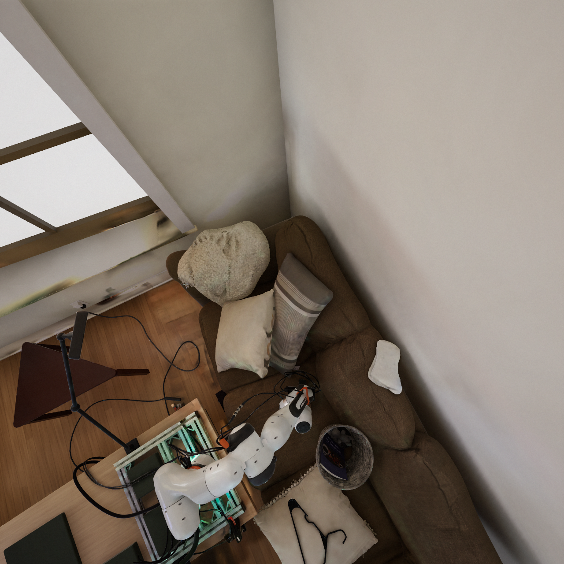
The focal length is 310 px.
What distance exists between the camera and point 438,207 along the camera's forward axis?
30.10 inches

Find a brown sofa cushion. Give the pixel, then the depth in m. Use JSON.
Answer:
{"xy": [350, 372], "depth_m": 1.515}

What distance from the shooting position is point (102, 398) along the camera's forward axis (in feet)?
7.735

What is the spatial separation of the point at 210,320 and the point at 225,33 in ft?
4.712

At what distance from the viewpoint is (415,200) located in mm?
839

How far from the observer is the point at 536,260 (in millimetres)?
577

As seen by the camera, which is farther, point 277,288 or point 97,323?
point 97,323

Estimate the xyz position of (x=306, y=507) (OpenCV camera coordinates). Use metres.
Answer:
(0.125, 1.131, 1.565)

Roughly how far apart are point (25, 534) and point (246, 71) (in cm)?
232.7

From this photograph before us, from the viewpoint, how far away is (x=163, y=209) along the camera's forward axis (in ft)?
5.659

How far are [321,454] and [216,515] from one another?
565 mm

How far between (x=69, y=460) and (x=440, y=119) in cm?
295.5

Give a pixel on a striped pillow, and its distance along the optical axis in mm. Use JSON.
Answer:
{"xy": [294, 315], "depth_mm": 1581}

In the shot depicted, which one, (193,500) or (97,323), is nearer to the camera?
(193,500)

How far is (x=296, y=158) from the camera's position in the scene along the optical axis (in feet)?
5.388

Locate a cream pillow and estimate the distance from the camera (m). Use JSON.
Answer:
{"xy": [253, 345], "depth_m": 1.610}

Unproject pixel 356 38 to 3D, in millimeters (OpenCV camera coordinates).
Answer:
(179, -582, 746)

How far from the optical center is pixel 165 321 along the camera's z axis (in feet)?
8.144

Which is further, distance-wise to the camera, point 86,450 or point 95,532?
point 86,450

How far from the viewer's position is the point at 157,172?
1487 mm
